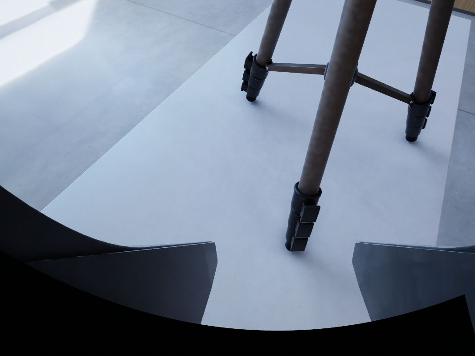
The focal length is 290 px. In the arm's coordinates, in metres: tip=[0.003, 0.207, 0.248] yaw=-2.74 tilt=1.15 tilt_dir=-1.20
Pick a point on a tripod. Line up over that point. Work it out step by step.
Tripod: pixel (350, 39)
Where the gripper would land: (268, 321)
Error right in the picture ≈ 0.042 m
Error up in the picture ≈ 0.129 m
Picture right, in the arm's axes = (cos(yaw), sin(yaw)) = (cos(-2.74), sin(-2.74)) = (-0.920, -0.391)
Picture up, in the arm's axes = (-sin(yaw), cos(yaw)) = (0.391, -0.920)
Move = error right · picture right + error up · picture up = 0.042 · (-0.920, -0.391) + 0.129 · (0.391, -0.920) = (0.012, -0.135) m
New position = tip + move = (0.003, 0.207) + (0.012, -0.135) = (0.015, 0.072) m
Length of the move = √(0.012² + (-0.135)²) = 0.136 m
Lined up before the move (within 0.02 m)? 0.136 ≥ 0.02, so no
